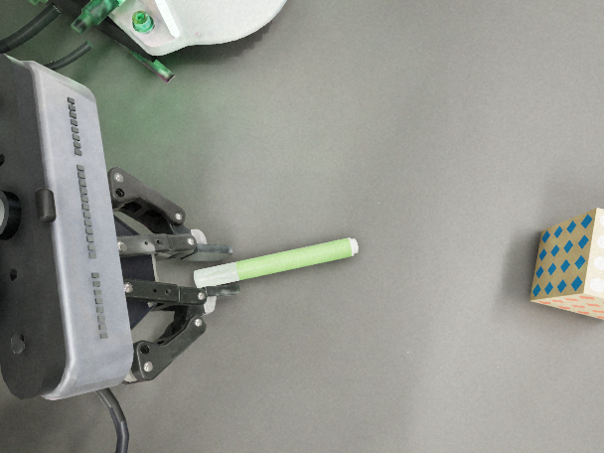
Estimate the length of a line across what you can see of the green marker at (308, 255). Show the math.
Real size ≈ 9.7 cm
Opposite edges: (237, 271), (357, 245)
Size in the image = √((357 − 237)² + (271 − 245)²) = 123 px
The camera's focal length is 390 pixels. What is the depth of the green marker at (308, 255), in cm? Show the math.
Distance = focal length × real size ÷ size in the image = 390 × 9.7 ÷ 123 = 30.8 cm
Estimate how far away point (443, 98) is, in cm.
34.2
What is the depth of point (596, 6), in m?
0.350
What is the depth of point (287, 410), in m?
0.305
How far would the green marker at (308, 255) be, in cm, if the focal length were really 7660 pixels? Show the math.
Distance = focal length × real size ÷ size in the image = 7660 × 9.7 ÷ 123 = 604.1 cm
